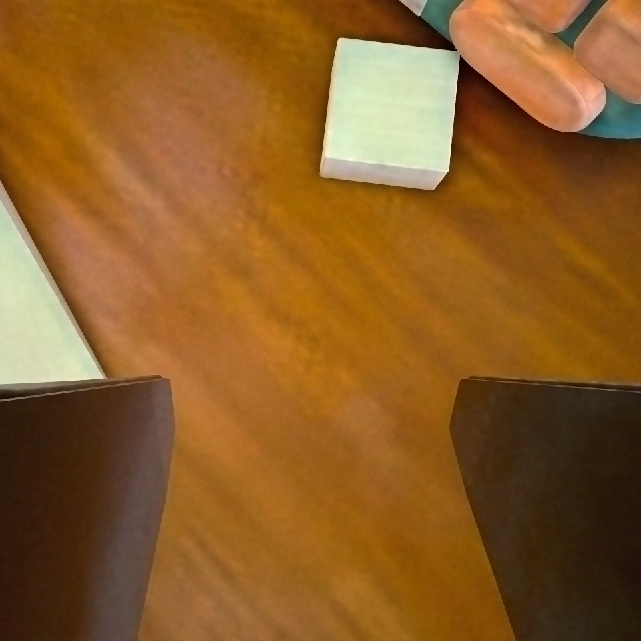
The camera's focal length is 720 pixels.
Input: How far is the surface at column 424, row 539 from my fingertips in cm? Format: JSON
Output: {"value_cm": 7.3}
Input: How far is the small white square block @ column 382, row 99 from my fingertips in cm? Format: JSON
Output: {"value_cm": 8.4}
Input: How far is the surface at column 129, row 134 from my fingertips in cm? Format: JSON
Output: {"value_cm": 9.8}
